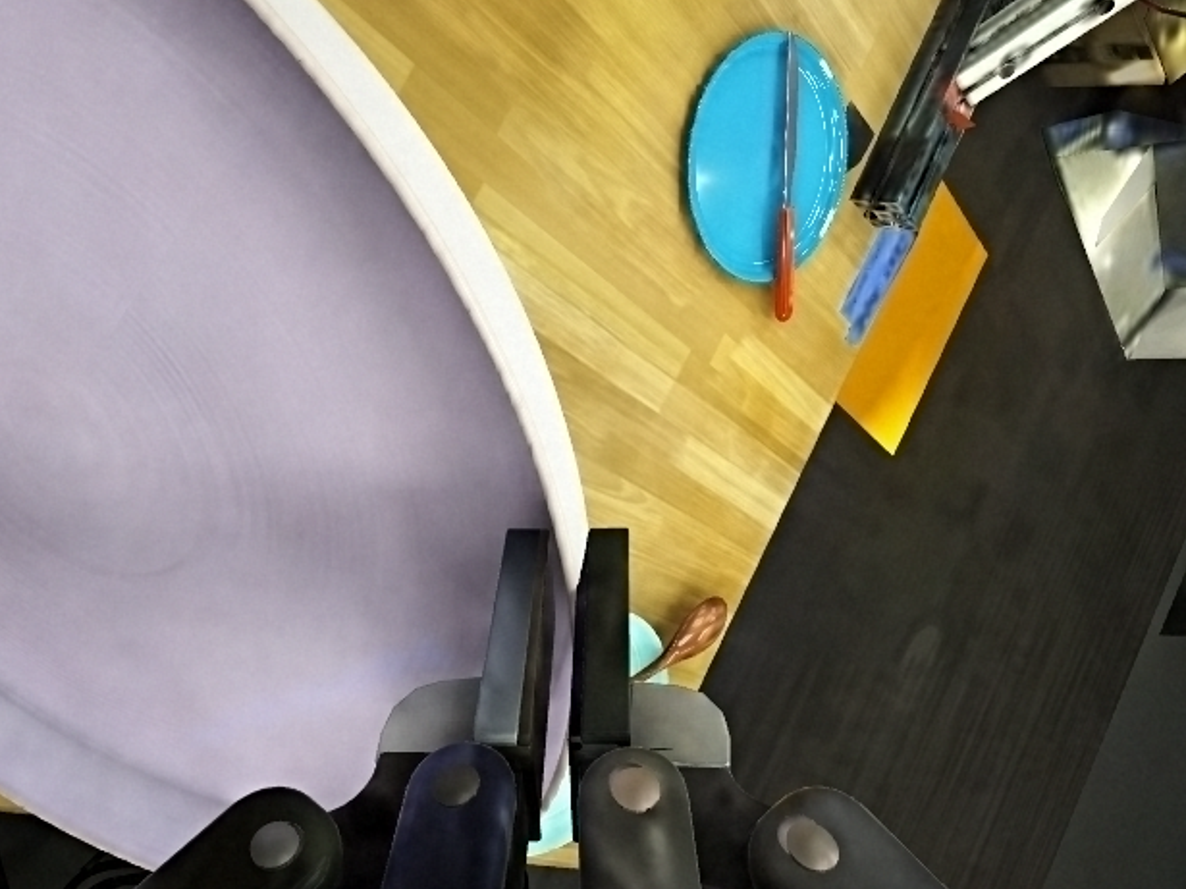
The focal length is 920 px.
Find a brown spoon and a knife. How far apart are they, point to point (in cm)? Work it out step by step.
Brown spoon: at (689, 631), depth: about 69.5 cm
Knife: at (781, 301), depth: about 69.4 cm
Offset across the image: about 25.9 cm
Depth offset = 69.5 - 69.4 = 0.1 cm
Total distance = sqrt(offset across the image^2 + depth offset^2) = sqrt(25.9^2 + 0.1^2) = 25.9 cm
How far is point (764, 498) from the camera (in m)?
0.77
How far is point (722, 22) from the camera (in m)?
0.62
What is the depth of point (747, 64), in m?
0.64
